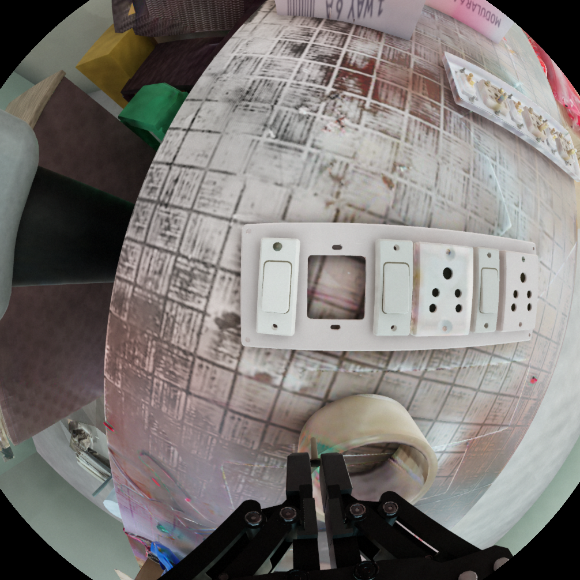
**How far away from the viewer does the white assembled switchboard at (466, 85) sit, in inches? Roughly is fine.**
About 5 inches.

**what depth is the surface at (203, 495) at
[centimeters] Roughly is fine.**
The surface at (203, 495) sits about 17 centimeters away.

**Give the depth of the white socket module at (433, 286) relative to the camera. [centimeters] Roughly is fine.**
It's about 13 centimeters away.

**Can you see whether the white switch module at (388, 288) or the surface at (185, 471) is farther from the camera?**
The surface at (185, 471) is farther.

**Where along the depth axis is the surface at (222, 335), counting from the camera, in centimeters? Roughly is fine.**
I'd estimate 16 centimeters.

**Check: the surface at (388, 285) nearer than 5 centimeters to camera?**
no

